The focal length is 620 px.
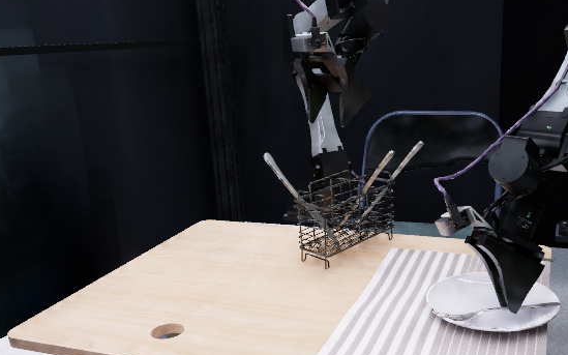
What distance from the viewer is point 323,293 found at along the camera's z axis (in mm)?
1040

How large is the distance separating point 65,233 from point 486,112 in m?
1.567

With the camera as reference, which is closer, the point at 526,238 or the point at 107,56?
the point at 526,238

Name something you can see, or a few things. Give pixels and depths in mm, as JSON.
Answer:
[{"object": "black wire cutlery holder", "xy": [318, 240], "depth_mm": 1216}]

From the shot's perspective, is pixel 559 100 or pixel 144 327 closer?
pixel 559 100

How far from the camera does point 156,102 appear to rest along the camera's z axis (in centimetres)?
252.1

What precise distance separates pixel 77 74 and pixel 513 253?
5.407 ft

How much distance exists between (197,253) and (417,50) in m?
1.430

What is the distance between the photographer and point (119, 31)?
2.302 metres

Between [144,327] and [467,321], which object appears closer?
[467,321]

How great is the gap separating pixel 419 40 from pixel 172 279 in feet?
5.139

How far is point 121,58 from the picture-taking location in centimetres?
231.2

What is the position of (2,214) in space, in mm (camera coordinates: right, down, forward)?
(-846, 118, 1944)

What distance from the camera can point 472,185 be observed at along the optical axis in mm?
2394

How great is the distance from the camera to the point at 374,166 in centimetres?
189.4

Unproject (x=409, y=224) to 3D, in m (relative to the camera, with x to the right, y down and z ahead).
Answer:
(0.391, 0.145, 1.883)

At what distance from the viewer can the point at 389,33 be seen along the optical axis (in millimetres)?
2383

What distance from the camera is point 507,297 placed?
86.2 centimetres
